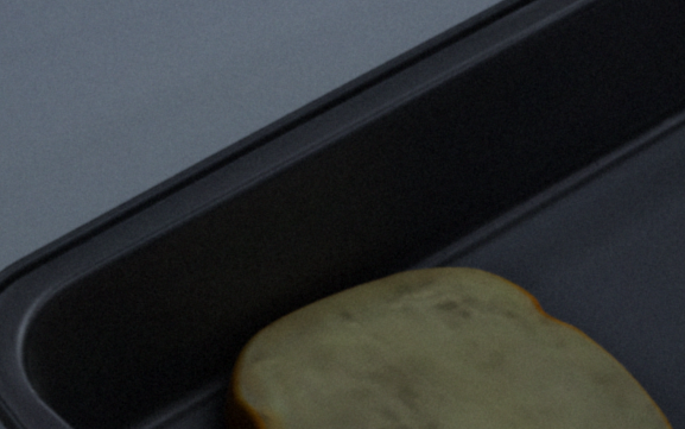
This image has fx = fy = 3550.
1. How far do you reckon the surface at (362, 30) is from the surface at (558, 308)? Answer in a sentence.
The direct distance between the surface at (362, 30) and the surface at (558, 308) works out to 14.0 centimetres.
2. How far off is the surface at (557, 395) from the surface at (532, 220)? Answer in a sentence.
The straight-line distance between the surface at (532, 220) and the surface at (557, 395) is 9.1 centimetres.
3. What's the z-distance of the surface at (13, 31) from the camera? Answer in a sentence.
Looking through the camera, the surface at (13, 31) is about 111.0 centimetres away.
